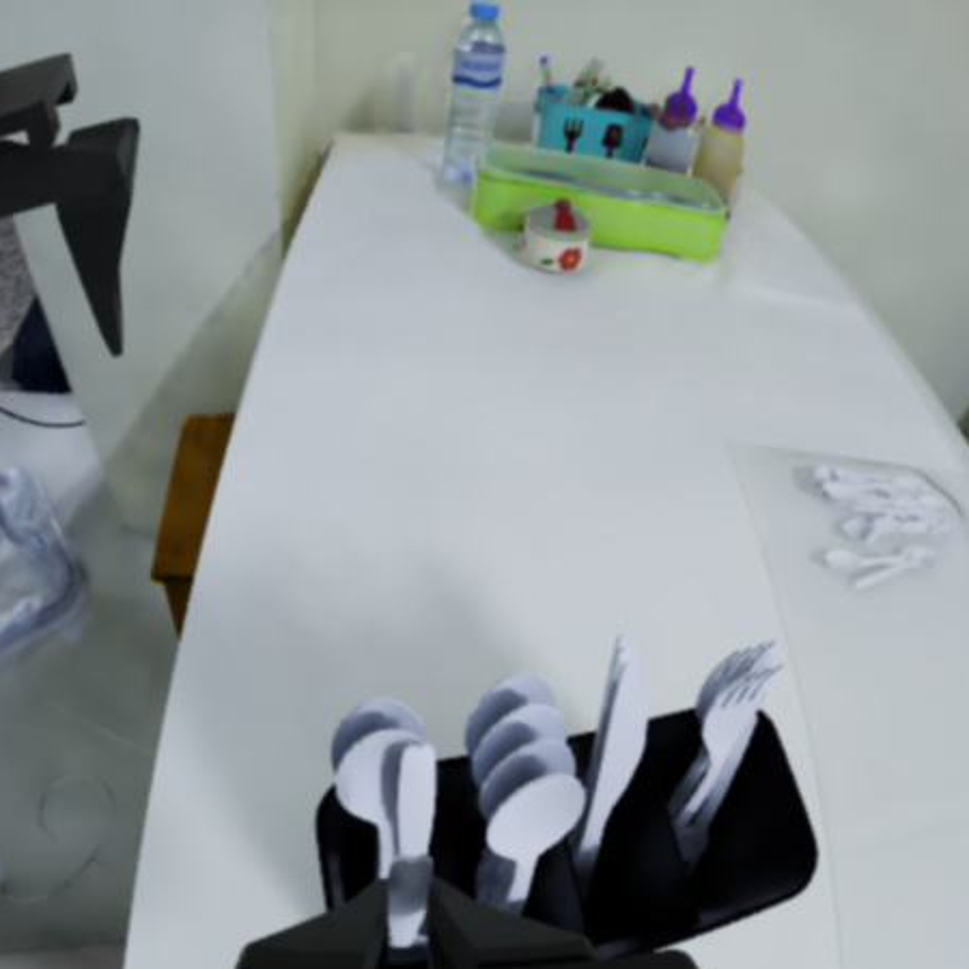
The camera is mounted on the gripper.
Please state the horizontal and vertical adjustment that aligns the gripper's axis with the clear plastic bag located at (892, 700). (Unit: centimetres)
The alignment correction needed for the clear plastic bag located at (892, 700) in gripper coordinates is 34.1 centimetres right and 3.0 centimetres down.
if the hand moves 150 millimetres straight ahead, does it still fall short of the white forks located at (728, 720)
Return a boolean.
False
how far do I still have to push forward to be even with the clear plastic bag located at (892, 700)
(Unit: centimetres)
Only counting the approach direction, the clear plastic bag located at (892, 700) is forward of the fingertip plane by 21.2 centimetres.
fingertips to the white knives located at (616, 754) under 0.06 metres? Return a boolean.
False
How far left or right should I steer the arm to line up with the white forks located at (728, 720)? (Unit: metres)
Laterally, the white forks located at (728, 720) lies away from the gripper tips by 0.123 metres right.
